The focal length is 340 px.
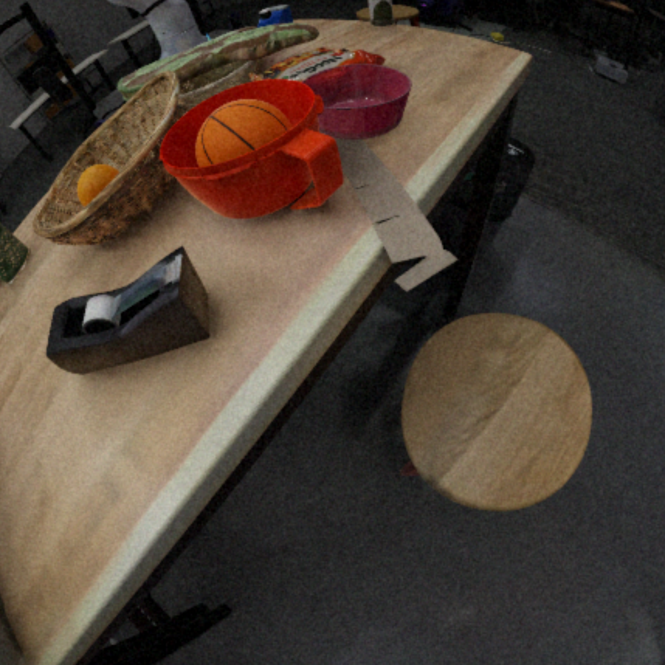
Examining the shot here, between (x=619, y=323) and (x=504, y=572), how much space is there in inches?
43.55

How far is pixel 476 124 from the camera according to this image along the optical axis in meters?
0.30

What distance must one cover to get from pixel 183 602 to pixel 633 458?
185.2 cm

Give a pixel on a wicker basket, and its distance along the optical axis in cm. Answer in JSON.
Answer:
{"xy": [146, 152], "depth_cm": 25.0}

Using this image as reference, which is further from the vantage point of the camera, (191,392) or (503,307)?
(503,307)

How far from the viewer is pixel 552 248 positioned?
1321 millimetres

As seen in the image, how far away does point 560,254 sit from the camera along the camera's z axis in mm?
1303

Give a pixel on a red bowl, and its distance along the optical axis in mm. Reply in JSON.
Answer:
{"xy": [270, 182], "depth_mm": 238}

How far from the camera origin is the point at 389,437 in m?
1.15

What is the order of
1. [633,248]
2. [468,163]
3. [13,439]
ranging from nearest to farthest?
[13,439], [468,163], [633,248]

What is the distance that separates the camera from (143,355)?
0.787ft

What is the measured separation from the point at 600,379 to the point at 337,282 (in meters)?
1.36

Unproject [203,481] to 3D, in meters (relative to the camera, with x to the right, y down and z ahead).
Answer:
(-0.087, 0.102, 0.208)

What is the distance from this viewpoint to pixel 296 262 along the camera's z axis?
0.26 metres

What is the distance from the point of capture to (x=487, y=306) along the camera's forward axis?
127.5cm

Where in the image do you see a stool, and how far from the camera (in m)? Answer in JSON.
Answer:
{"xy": [506, 391], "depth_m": 0.504}

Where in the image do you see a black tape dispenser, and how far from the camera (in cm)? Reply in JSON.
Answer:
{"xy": [174, 312], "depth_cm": 20.2}

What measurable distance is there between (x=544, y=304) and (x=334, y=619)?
1444 mm

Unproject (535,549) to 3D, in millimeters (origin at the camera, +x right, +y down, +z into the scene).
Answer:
(711, 759, 888)

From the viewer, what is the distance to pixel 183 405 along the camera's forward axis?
0.23m

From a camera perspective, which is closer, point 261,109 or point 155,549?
point 155,549
